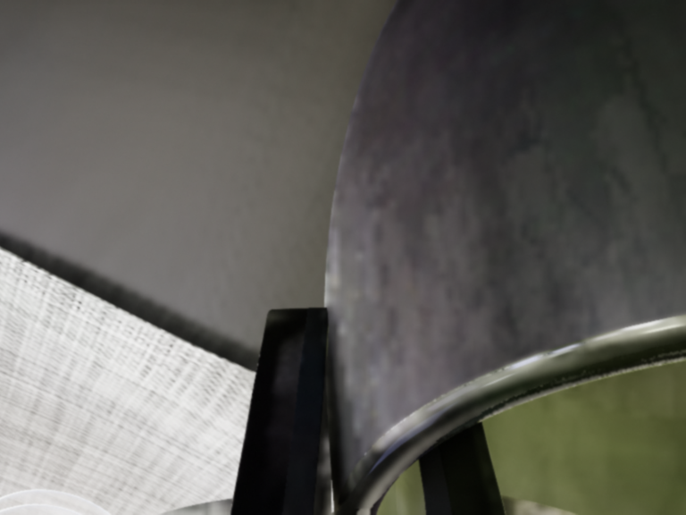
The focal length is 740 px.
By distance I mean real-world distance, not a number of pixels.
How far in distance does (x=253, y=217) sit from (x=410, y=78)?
12.5 centimetres

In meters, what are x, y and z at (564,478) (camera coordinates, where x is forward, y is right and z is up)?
(0.126, 0.038, -0.038)

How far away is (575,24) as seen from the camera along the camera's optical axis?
6.1 cm

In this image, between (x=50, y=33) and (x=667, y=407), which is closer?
(x=667, y=407)

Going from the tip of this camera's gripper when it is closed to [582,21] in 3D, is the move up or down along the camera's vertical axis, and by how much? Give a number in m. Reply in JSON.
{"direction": "up", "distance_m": 0.033}

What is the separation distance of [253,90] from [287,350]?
10.3cm

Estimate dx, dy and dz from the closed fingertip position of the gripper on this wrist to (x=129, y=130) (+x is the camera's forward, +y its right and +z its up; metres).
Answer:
(0.093, -0.055, 0.045)

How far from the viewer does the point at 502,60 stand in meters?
0.065

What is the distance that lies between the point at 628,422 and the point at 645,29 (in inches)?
3.86

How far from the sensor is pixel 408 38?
0.083 meters

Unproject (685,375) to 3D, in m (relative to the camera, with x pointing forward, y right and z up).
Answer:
(0.142, 0.066, -0.023)

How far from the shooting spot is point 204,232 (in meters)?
0.205

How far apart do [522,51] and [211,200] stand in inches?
5.59

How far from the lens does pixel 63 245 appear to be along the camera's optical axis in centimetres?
22.0

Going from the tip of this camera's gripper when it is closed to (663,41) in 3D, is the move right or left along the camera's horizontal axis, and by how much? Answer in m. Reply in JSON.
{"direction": "right", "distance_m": 0.021}

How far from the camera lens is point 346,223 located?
0.080 meters

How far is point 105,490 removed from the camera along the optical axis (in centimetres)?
33.3

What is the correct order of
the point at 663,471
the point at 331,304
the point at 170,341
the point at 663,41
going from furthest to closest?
1. the point at 170,341
2. the point at 663,471
3. the point at 331,304
4. the point at 663,41

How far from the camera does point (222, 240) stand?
206 millimetres

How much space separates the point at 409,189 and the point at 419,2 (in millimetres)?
30

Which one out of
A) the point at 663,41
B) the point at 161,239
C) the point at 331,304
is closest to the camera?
the point at 663,41

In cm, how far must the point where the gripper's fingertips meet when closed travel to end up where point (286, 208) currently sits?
10.7

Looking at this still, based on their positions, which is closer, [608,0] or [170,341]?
[608,0]

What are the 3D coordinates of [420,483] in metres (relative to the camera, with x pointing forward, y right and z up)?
(0.065, 0.007, -0.020)

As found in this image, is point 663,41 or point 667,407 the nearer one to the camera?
point 663,41

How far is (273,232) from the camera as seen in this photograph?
0.200 metres

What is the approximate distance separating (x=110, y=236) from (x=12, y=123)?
0.133 feet
